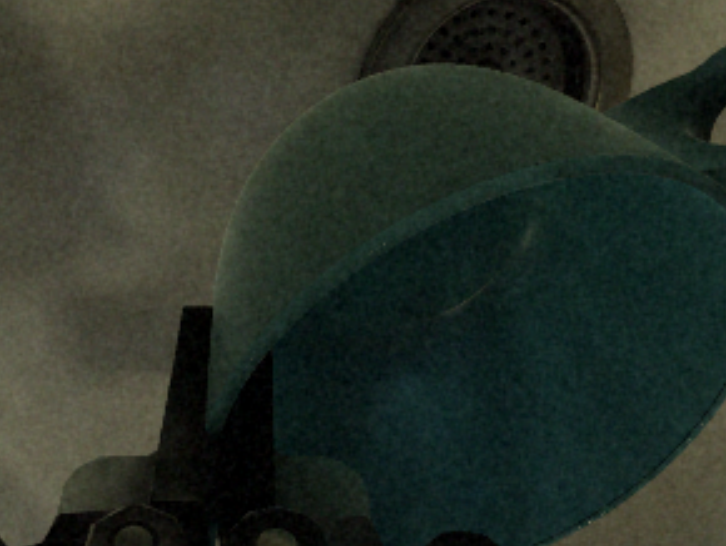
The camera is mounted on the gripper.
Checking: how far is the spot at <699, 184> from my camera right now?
~7.6 centimeters
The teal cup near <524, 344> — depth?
~15.9 centimeters
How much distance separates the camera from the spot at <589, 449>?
~13.8 centimeters
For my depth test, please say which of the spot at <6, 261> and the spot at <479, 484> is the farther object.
the spot at <6, 261>
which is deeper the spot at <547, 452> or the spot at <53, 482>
the spot at <53, 482>
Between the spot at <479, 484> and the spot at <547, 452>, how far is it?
~1.7 centimeters
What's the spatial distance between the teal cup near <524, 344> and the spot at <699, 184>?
~8.8 centimeters
